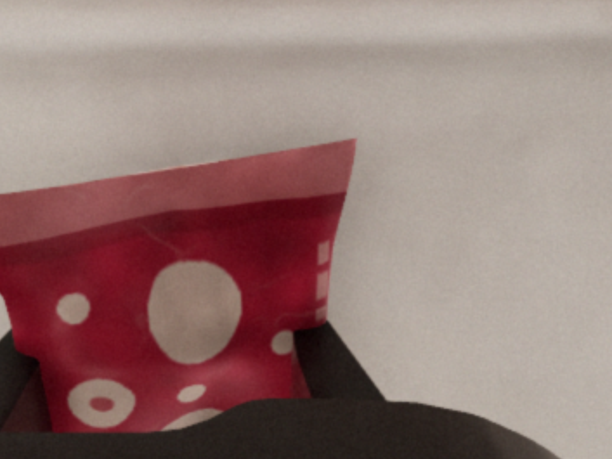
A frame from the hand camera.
Prompt: distance camera point 139,239
Tell me briefly.
Response: Around 0.112 meters.

Prompt: Point 585,433 and point 188,376: which of them is farther from the lens? Answer in a sentence.
Response: The more distant is point 585,433.

Prompt: How far away does point 588,208 sit from the point where this was shot? Answer in a sentence.
Response: I'd say 0.162 meters.

Prompt: how much further back is point 89,66 compared to point 54,222
Tell me briefly.
Response: By about 0.037 meters.

Prompt: 0.064 meters — is point 332,158 closer than that to the camera? Return a boolean.
Response: false

